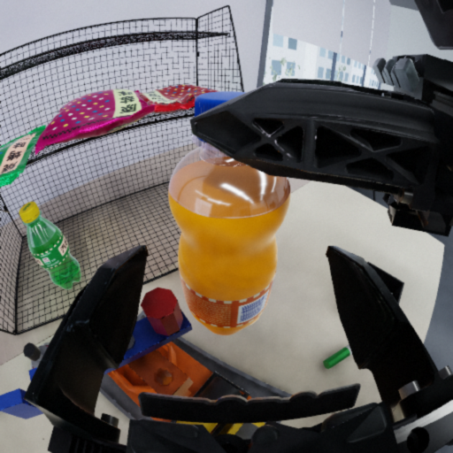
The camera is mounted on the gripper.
(1) Fingertips: closer than 68 cm to the surface at [16, 153]? Return JSON.
Solution: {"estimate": true}
(2) I'm the arm. In my wrist camera, how far is the battery above or below where I'm pointing (cm)? Return JSON. Count up as positive.
Solution: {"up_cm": -20.4}
(3) what sideways move puts the gripper in line with the black wire rack at pixel [193, 32] (cm)? Return JSON. Count left as positive.
Solution: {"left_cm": 5.7}
(4) Where's the magenta chip bag at pixel [65, 125] relative to you, gripper frame, all three ways (cm)? Return JSON. Positive means left and up and forward.
Solution: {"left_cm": 19.6, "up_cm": 5.2, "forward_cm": 16.6}
(5) Identify whether the green soda bottle at pixel [57, 251] is left or right of the gripper in the image. Return JSON.
Solution: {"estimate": "left"}
(6) The surface at [323, 335] is the target. How far do I shift sideways and vertically to align (cm)? Return JSON. Use signs: + is left and up.
Solution: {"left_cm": -12.8, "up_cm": -21.2}
(7) The battery, left of the hand or right of it? Return JSON.
Solution: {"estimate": "right"}
